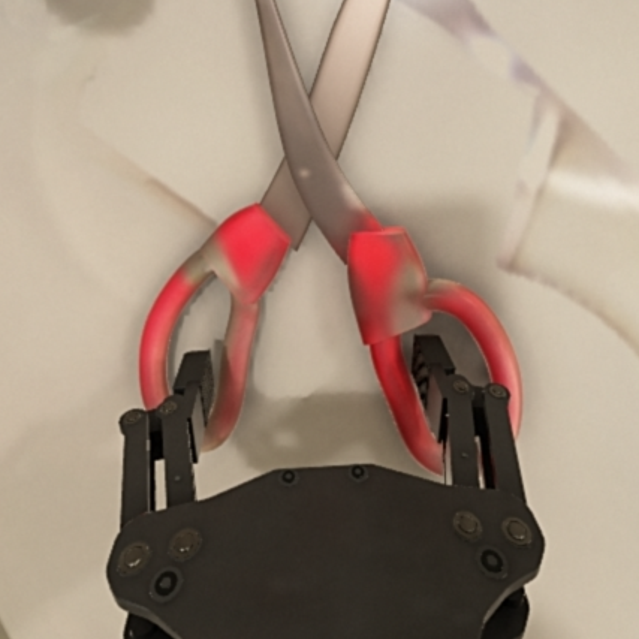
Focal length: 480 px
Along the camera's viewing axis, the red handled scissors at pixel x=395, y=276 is 16.1 centimeters out.
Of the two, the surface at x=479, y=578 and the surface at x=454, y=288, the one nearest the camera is the surface at x=479, y=578.
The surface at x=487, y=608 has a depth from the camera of 10.9 centimeters.
